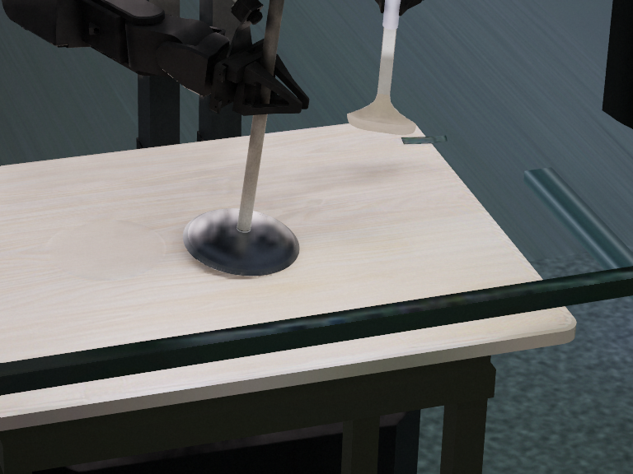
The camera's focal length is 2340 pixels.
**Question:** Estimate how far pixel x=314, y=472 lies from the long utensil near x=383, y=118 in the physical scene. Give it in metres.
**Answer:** 0.67 metres.

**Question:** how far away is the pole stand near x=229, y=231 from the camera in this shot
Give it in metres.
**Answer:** 2.92 metres.

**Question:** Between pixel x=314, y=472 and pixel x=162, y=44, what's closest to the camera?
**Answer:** Pixel x=162, y=44.

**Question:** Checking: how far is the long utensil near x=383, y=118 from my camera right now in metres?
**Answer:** 3.05 metres.

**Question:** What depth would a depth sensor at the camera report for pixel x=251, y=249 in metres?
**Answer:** 2.90 metres.

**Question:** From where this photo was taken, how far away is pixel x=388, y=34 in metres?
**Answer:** 2.94 metres.

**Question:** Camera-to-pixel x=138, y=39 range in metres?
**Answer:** 2.87 metres.

